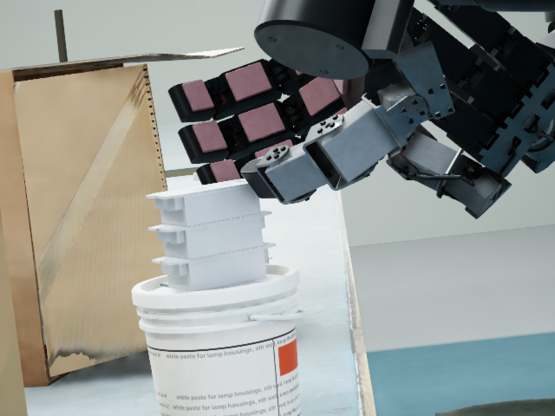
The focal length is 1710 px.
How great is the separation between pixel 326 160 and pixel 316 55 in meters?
0.215

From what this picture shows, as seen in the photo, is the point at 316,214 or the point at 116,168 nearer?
the point at 116,168

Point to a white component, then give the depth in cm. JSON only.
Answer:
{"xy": [227, 242], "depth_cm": 119.6}

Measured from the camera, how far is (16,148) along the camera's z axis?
4.743ft

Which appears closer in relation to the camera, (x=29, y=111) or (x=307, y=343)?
(x=29, y=111)

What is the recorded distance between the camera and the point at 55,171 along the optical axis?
1.442 metres

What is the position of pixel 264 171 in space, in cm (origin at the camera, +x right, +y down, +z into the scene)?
(-0.9, -2.5, 117.0)

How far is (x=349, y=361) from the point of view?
1430 mm

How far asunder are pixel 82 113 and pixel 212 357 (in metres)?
0.339

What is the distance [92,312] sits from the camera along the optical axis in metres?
1.457

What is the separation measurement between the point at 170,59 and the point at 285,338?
1.463 ft

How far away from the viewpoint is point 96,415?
52.60 inches

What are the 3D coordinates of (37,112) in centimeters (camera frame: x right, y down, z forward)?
(-20.2, -8.1, 143.6)

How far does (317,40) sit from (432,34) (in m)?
0.410

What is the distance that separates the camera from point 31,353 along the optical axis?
57.87 inches

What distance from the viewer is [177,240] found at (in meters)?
1.181

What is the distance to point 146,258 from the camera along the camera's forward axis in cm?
144.5

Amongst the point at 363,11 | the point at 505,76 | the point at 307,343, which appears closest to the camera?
the point at 363,11
